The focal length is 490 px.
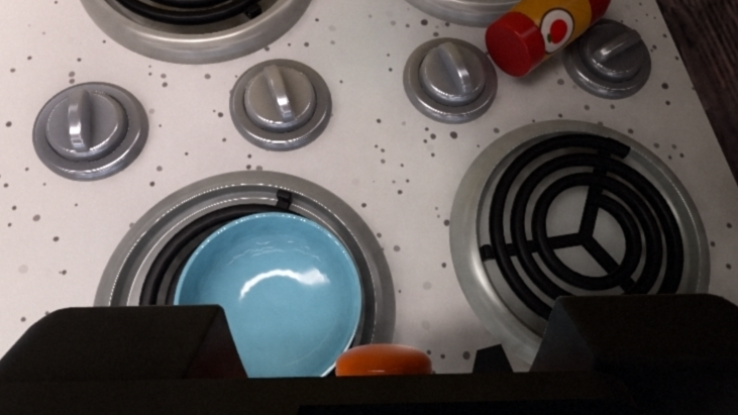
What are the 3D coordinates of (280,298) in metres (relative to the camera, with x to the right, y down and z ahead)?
(-0.039, 0.040, 0.217)

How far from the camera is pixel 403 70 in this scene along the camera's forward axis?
0.28 metres

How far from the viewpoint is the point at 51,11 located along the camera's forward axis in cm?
27.4

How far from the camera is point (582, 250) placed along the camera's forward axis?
25.1 cm

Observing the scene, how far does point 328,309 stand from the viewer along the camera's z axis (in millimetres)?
214

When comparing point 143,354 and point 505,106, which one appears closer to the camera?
point 143,354

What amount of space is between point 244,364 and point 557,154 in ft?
0.63

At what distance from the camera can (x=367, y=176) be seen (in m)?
0.26

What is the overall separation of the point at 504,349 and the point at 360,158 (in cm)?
12.2

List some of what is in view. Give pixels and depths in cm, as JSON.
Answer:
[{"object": "dial", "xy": [74, 126], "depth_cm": 23.4}, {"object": "sauce bottle", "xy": [567, 18], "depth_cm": 25.7}]

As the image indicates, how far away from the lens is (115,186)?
248 millimetres

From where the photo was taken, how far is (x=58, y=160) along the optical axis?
0.24m

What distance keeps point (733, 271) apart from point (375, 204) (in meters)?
0.20

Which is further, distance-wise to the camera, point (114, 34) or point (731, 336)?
point (114, 34)

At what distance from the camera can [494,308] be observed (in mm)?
232

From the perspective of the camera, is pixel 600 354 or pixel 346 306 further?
pixel 346 306

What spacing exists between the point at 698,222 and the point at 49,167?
33.2 cm

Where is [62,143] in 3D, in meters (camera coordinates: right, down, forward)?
(-0.149, -0.031, 0.240)
